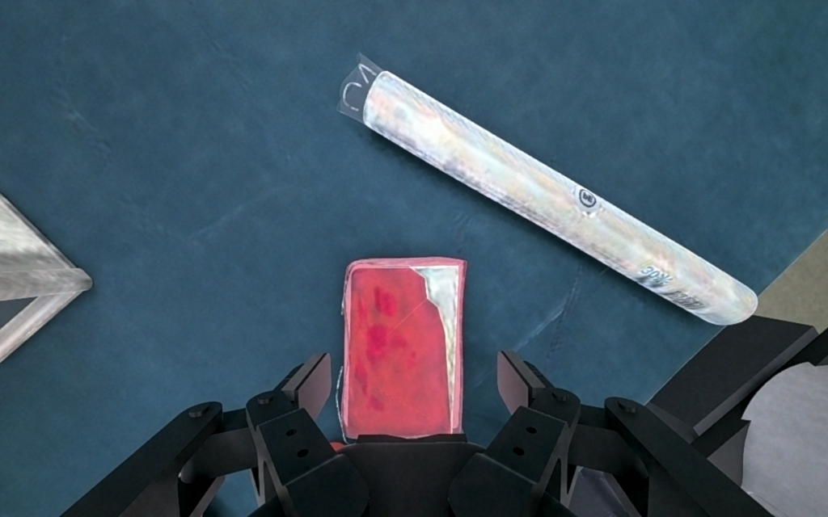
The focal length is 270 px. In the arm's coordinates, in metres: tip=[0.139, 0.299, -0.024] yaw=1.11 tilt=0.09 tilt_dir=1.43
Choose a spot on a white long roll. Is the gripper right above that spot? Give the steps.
White long roll: at (472, 142)
Where the gripper would land: (409, 339)
Gap right in the image ≈ 0.041 m
Gap up in the image ≈ 0.127 m
Image right, in the arm's axes = (cos(yaw), sin(yaw)) = (cos(1.11), sin(1.11)) = (0.445, 0.896)
Image up, in the arm's axes = (-sin(yaw), cos(yaw)) = (-0.896, 0.445)
Move = gap right × image right + gap up × image up = 0.041 × (0.445, 0.896) + 0.127 × (-0.896, 0.445) = (-0.096, 0.093) m
New position = tip + move = (0.139, 0.299) + (-0.096, 0.093) = (0.043, 0.392) m
Length of the move = √((-0.096)² + 0.093²) = 0.134 m
Lined up (within 0.02 m)? 0.134 ≥ 0.02, so no
